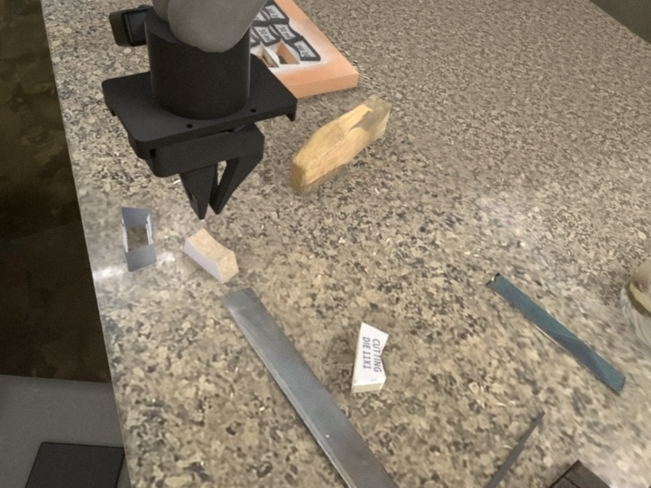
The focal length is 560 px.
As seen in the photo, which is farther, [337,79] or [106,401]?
[106,401]

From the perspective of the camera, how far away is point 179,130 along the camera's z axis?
1.019 ft

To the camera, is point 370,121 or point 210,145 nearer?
point 210,145

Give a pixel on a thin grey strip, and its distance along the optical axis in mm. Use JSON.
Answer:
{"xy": [517, 450], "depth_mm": 389}

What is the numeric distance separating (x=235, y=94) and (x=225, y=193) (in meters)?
0.082

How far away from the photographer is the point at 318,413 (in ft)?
1.275

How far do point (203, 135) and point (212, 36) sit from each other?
6.2 centimetres

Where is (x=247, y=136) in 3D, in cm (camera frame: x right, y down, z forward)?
(-4.7, -6.6, 34.1)

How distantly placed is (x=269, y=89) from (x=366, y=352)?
195mm

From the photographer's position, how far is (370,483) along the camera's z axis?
0.362 m

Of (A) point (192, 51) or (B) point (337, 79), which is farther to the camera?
(B) point (337, 79)

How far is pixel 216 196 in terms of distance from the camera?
396 mm

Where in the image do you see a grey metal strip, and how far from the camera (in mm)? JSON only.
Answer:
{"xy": [306, 399], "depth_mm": 394}

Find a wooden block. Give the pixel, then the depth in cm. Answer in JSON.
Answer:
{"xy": [349, 134], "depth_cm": 53.3}

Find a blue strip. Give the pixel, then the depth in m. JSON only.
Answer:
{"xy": [618, 380], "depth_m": 0.439}

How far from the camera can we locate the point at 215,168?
0.399m

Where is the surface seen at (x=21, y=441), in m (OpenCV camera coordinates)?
(-0.545, 0.355, 1.004)

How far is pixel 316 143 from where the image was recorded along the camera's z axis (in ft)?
1.711

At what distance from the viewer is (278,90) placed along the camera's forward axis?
350 millimetres

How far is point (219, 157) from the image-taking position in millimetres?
337

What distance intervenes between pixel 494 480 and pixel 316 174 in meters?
0.293
